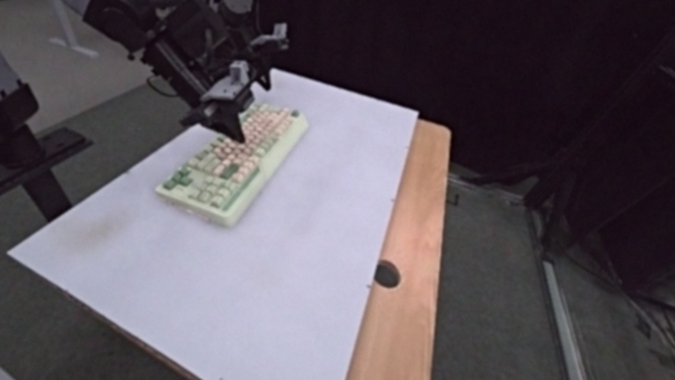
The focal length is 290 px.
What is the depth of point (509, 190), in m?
1.704
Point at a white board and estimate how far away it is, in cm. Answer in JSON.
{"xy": [278, 267], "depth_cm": 45.2}
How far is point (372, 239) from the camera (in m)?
0.509
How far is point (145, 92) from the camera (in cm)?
213.6
